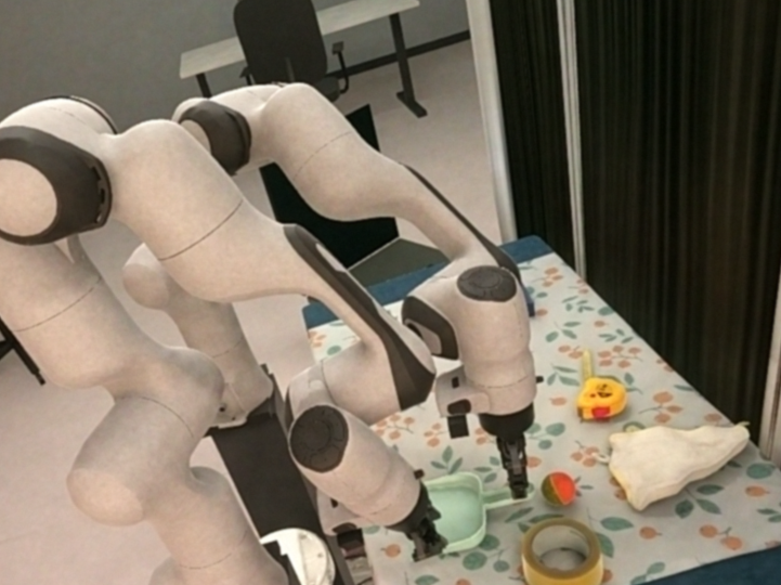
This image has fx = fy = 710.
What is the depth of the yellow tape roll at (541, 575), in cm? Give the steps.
Actual size ~ 9.9 cm
Edge pixels: (523, 564), (601, 555)
Size in pixels = sqrt((601 - 523)**2 + (564 - 555)**2) = 79 px
Distance from the camera = focal length * actual size / size in pixels = 710 * 9.9 / 79 = 89.0 cm
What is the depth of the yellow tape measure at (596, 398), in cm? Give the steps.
Actual size ~ 7.5 cm
Edge pixels: (577, 398), (625, 398)
Size in pixels = 625 - 577 = 48 px
Distance from the camera = focal length * actual size / size in pixels = 710 * 7.5 / 48 = 110.9 cm
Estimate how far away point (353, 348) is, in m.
0.815
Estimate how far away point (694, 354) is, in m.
1.526
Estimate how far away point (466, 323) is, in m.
0.841
